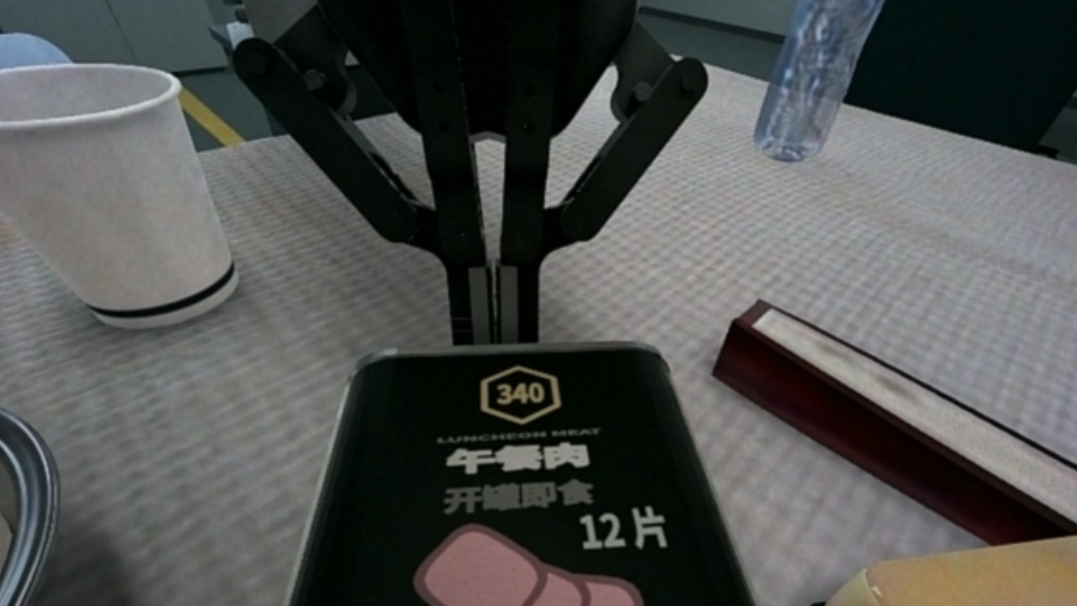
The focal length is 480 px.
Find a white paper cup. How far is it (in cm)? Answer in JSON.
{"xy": [136, 248], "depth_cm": 18.5}
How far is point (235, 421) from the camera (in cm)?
17.6
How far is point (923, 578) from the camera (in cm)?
11.7
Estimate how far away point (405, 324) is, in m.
0.222
